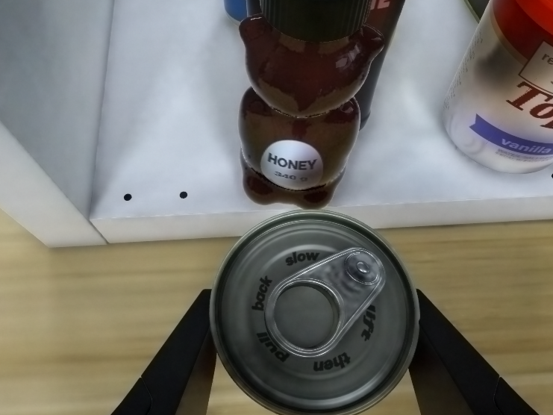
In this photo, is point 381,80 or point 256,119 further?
point 381,80

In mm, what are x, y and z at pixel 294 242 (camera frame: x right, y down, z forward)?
(5, 10, 130)

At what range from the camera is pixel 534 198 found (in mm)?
279

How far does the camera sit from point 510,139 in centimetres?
25.0

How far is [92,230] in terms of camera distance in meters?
0.274

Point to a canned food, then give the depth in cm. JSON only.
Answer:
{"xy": [272, 303], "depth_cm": 12.2}

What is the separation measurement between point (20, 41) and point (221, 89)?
0.428 feet

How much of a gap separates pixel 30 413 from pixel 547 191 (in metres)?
0.320

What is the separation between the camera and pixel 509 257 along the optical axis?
298mm

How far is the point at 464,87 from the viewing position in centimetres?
25.8

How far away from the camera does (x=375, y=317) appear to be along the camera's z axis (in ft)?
0.403

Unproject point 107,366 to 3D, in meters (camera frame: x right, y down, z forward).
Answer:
(-0.096, 0.090, 0.265)

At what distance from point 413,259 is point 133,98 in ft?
0.681

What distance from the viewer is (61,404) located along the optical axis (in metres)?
0.256

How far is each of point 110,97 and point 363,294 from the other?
238mm

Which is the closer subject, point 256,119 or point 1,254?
point 256,119

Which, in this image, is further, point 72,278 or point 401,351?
point 72,278

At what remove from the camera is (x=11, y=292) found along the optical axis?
282 millimetres
